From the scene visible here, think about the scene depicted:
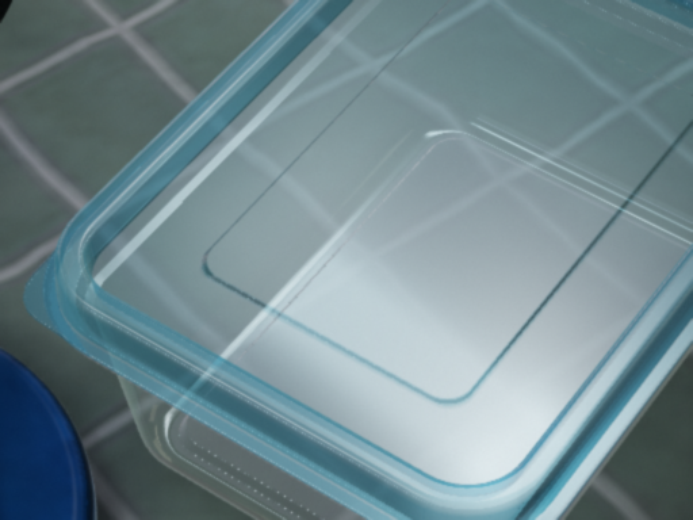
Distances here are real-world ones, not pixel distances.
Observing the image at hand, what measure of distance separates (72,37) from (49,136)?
0.033 meters

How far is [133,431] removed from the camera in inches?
17.93

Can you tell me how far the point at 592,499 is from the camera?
442mm

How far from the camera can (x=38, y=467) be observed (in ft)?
1.419

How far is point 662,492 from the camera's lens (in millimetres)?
443

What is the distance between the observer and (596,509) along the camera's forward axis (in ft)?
1.444

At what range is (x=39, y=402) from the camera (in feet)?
1.452

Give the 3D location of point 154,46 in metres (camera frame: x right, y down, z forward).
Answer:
(-0.046, -0.051, 0.527)

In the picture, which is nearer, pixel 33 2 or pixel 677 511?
pixel 677 511

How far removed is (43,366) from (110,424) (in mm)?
21

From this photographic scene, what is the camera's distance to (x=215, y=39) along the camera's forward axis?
52.8cm

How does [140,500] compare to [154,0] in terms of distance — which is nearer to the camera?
[140,500]

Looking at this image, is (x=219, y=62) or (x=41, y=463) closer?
(x=41, y=463)

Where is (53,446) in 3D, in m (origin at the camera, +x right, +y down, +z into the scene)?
(-0.058, 0.037, 0.436)

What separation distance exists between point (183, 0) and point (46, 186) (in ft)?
0.220

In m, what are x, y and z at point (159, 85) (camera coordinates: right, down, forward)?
(-0.044, -0.041, 0.518)

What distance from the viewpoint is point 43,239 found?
1.601 feet

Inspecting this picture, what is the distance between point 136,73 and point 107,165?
3.0cm

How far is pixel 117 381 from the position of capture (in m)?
0.463

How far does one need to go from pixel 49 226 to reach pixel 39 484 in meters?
0.079

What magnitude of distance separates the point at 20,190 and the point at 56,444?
0.270 ft
